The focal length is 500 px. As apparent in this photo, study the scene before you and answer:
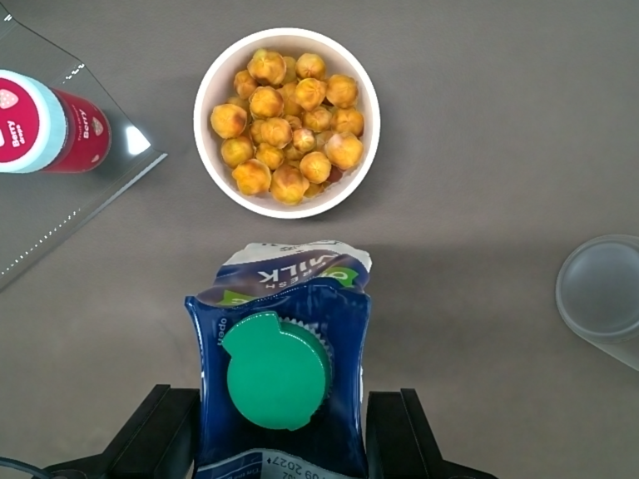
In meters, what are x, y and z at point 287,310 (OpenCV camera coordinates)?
(-0.010, 0.023, 0.162)

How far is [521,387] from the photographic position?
399mm

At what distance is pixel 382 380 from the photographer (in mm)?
400

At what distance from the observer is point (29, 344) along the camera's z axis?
400 millimetres

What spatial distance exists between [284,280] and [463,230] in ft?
0.736

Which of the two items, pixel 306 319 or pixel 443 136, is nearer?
pixel 306 319

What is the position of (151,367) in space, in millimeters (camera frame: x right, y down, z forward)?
(-136, 104, 401)

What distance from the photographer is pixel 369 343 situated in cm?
39.6

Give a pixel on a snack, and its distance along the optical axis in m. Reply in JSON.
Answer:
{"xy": [230, 122], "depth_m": 0.312}

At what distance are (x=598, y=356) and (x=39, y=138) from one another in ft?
1.380

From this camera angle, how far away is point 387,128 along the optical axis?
37.7 cm

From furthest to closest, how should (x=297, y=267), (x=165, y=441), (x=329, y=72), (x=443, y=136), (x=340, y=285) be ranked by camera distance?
1. (x=443, y=136)
2. (x=329, y=72)
3. (x=297, y=267)
4. (x=340, y=285)
5. (x=165, y=441)

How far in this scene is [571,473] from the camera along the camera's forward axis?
16.03 inches

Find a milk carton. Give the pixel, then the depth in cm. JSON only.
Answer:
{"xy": [264, 415], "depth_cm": 14.9}

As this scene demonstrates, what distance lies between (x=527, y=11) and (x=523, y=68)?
4.1 cm

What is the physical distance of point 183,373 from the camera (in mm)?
401

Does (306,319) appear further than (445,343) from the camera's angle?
No

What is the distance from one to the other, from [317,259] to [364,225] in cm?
18.0

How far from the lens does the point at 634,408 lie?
40.0 centimetres
